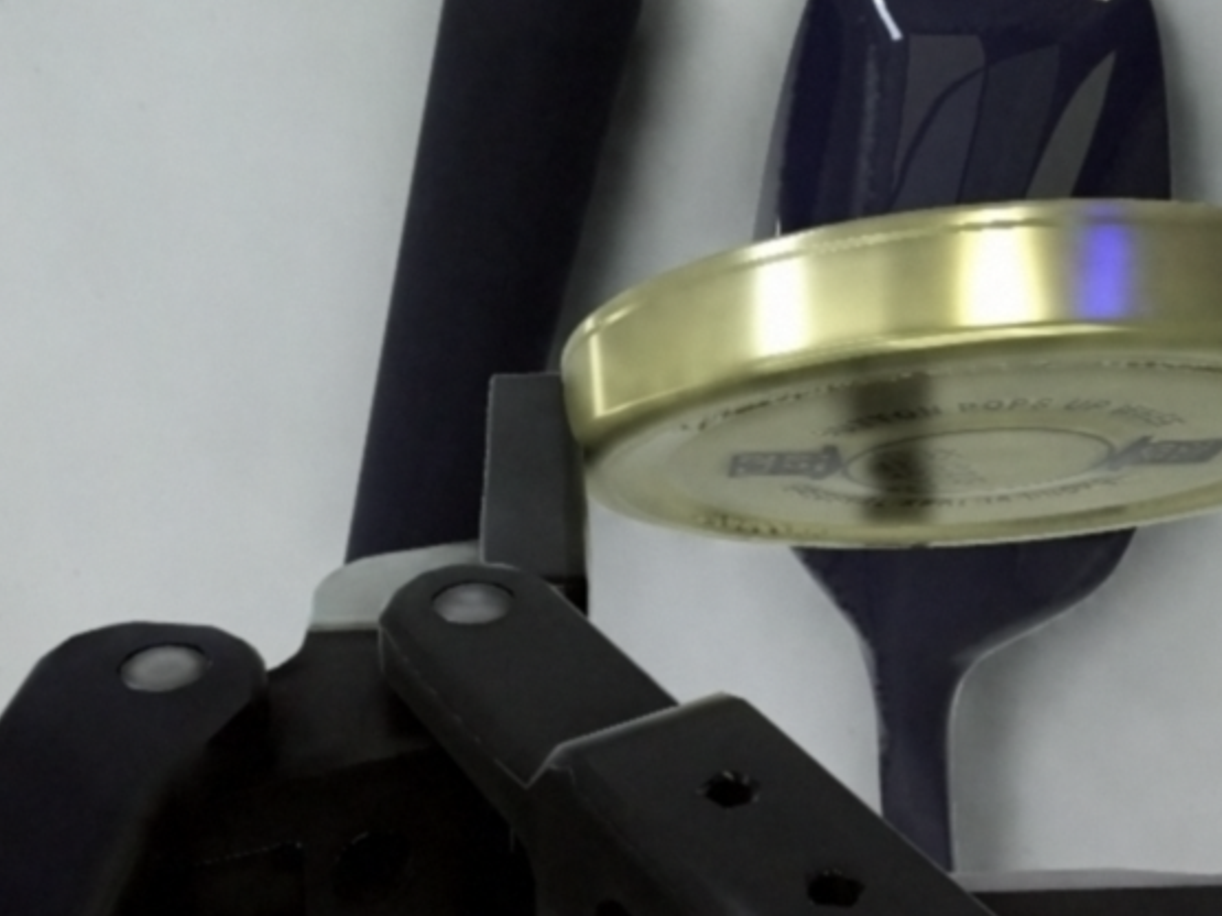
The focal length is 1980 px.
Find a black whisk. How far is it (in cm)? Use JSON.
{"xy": [549, 73], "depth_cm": 23.3}
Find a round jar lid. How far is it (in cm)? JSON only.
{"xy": [1190, 382], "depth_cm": 13.9}
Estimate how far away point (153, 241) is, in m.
0.32
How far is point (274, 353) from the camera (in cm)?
31.4
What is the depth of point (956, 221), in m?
0.13
